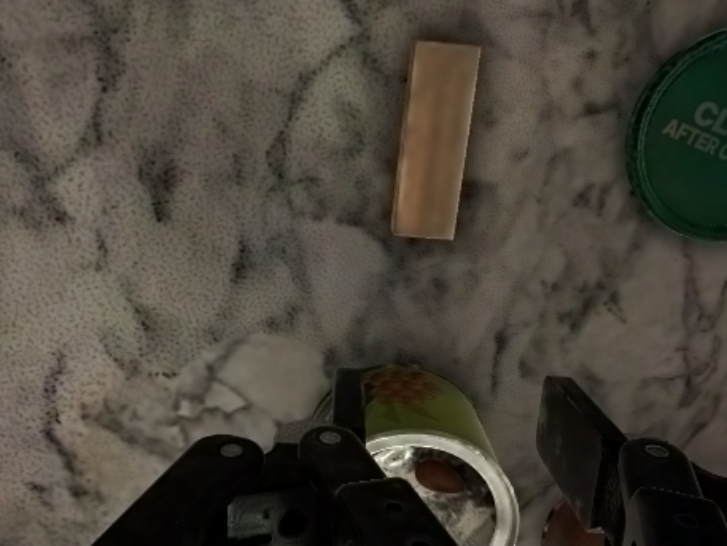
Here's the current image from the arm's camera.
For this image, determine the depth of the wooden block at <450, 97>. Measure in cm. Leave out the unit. 24.7
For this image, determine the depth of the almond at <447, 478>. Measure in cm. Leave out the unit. 25.9
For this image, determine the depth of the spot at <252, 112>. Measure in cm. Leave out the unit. 25.9
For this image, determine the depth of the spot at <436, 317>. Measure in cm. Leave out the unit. 28.8
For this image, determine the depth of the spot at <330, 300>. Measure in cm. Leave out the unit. 28.3
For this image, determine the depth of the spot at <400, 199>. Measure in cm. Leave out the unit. 25.6
